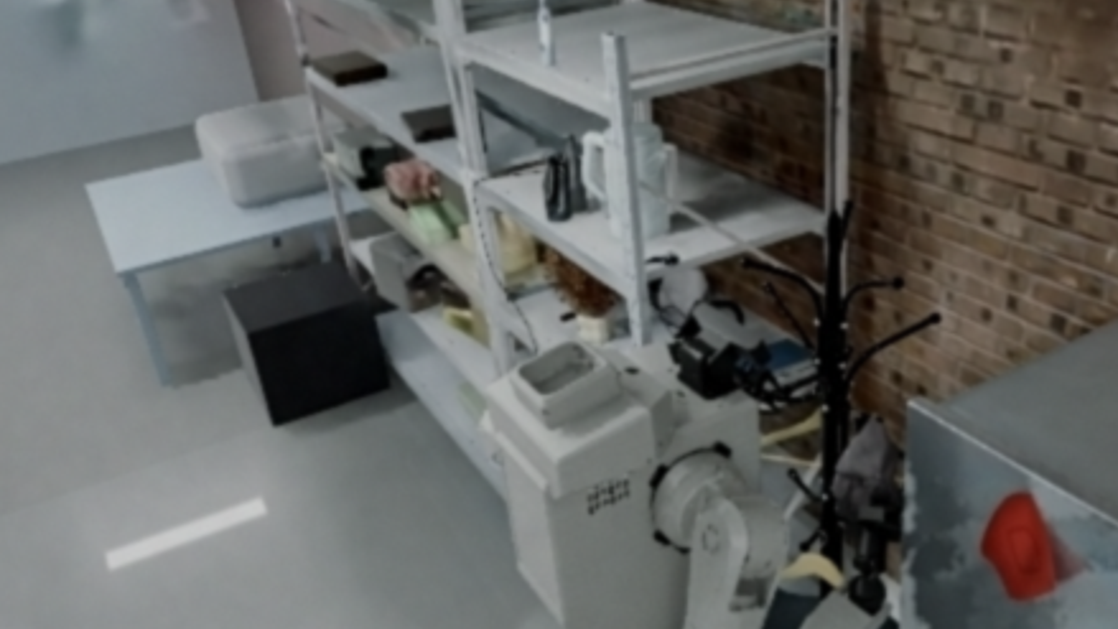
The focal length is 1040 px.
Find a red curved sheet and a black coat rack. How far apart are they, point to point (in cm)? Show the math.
Red curved sheet: at (1025, 564), depth ≈ 156.9 cm
Black coat rack: at (831, 426), depth ≈ 208.3 cm
Offset across the image ≈ 25.5 cm
Depth offset = 208.3 − 156.9 = 51.4 cm
Total distance = √(offset across the image² + depth offset²) = √(25.5² + 51.4²) = 57.4 cm
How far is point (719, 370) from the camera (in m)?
1.66
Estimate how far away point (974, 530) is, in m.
1.66
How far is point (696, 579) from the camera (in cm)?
153.7
